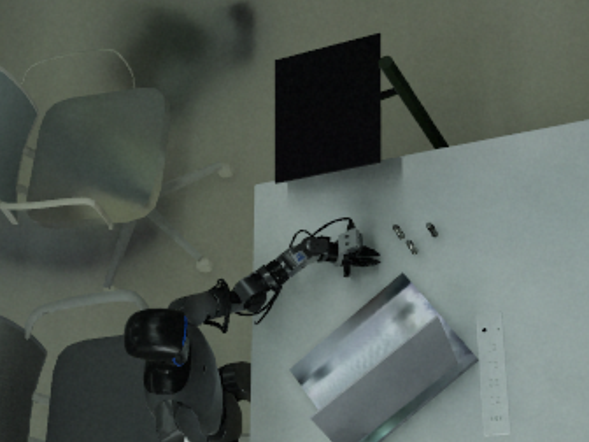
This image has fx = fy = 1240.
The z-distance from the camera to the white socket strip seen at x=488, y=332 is 2.85 m.
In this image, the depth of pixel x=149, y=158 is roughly 3.79 m.
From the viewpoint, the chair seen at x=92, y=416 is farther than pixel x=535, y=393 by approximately 0.70 m.
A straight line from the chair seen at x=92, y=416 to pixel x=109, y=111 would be 1.02 m long.
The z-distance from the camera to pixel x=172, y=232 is 4.08 m.
